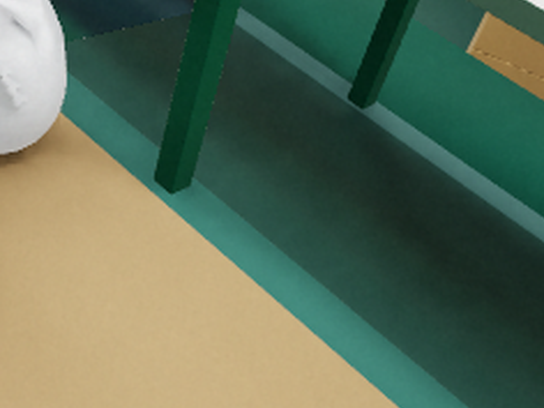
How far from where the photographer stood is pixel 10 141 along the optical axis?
0.891m

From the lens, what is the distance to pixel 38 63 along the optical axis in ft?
2.816

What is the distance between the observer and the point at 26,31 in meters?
0.849

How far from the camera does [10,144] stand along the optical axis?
0.896m
